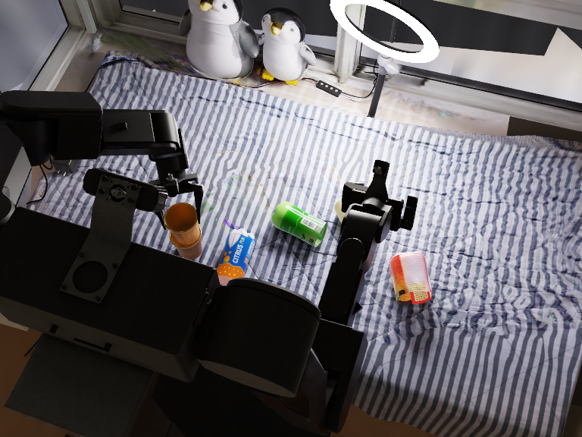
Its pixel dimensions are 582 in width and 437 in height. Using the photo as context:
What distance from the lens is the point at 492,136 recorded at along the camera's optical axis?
167.4cm

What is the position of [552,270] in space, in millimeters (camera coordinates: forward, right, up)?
(1481, 580, -115)

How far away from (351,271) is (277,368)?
1.438ft

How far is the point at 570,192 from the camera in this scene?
61.53 inches

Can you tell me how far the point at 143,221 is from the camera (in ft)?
5.186

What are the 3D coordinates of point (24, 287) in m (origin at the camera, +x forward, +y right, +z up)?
(0.756, -0.302, -0.079)

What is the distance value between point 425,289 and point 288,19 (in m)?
0.731

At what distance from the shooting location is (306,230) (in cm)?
151.1

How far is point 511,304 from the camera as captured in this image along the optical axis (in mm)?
1459

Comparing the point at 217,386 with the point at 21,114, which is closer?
the point at 21,114

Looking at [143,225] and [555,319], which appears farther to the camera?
[143,225]

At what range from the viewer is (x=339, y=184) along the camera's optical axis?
163.1 centimetres

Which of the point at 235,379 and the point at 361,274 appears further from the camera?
the point at 361,274

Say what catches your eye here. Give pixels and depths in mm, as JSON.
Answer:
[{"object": "red pink cup", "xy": [411, 284], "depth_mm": 1420}, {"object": "small white penguin plush", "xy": [281, 47], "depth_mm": 1690}, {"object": "green cut bottle cup", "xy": [312, 227], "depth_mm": 1509}, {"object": "ring light", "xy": [410, 20], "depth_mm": 1333}, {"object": "orange-brown paper cup", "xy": [177, 221], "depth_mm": 1461}, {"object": "large white penguin plush", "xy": [231, 51], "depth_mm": 1719}]

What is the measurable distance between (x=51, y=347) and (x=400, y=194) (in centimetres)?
98.4

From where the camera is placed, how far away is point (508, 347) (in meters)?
1.425

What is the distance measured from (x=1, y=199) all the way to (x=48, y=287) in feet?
0.550

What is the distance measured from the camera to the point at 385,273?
4.970 feet
